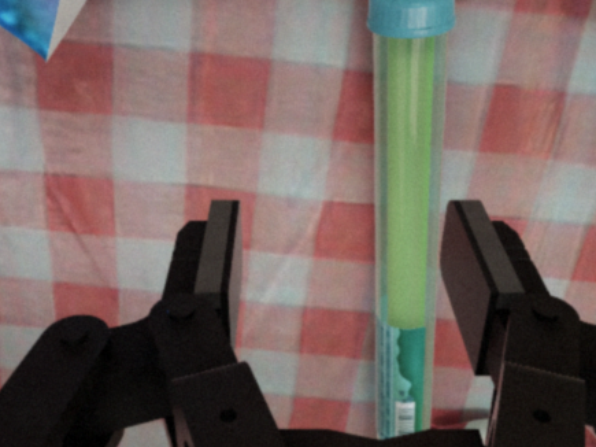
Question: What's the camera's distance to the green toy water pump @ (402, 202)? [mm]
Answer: 287 millimetres

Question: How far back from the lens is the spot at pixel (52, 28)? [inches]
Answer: 8.5 inches

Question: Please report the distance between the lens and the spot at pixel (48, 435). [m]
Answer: 0.108 metres

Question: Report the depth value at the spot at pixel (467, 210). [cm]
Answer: 16.3 centimetres

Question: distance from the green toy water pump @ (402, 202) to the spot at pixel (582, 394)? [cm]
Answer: 18.1 centimetres

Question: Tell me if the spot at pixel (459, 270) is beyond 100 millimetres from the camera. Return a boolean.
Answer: True

